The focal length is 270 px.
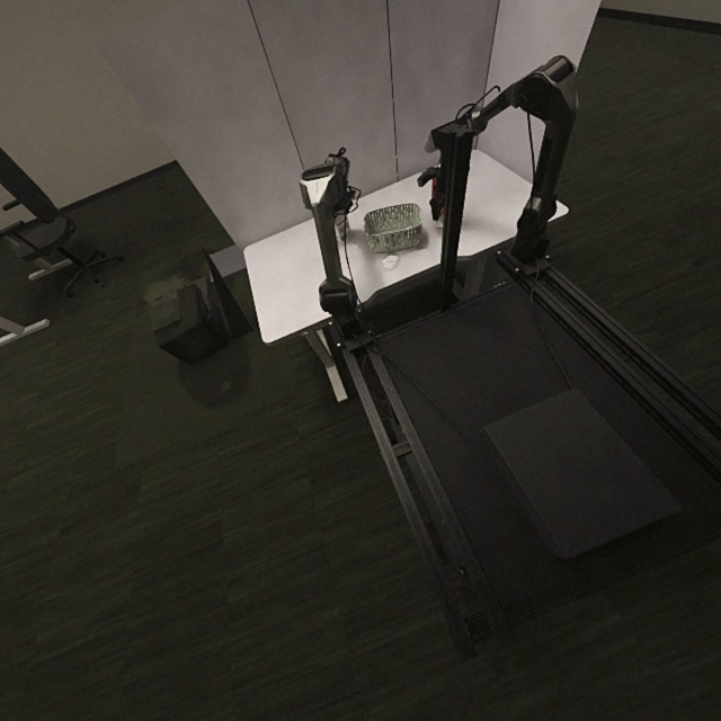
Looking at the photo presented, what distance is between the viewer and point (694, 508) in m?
0.525

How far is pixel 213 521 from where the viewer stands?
1409mm

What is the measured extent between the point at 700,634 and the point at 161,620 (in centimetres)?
212.4

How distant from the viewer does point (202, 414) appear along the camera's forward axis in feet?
5.725

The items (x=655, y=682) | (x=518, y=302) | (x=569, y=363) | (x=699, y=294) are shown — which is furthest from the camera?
(x=699, y=294)

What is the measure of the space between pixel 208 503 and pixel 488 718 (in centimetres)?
144.7

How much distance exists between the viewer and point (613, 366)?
0.658 meters

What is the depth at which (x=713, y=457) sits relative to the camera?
1.763 feet

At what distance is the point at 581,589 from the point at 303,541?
1124 millimetres

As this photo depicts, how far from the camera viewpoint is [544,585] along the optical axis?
51.5 cm

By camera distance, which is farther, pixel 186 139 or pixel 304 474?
pixel 304 474

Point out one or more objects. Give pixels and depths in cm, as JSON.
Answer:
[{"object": "green basket", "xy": [377, 245], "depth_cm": 99.4}, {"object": "black case", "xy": [206, 328], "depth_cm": 179.2}]

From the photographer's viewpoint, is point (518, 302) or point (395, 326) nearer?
point (518, 302)

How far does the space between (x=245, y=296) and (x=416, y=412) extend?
1.975 m

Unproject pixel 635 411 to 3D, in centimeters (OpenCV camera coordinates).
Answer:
(64.2, 11.9, 62.4)

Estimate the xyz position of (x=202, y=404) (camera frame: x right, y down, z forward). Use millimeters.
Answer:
(-1053, 296, 1779)

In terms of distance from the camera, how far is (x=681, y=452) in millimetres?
571

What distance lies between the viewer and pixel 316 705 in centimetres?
101.1
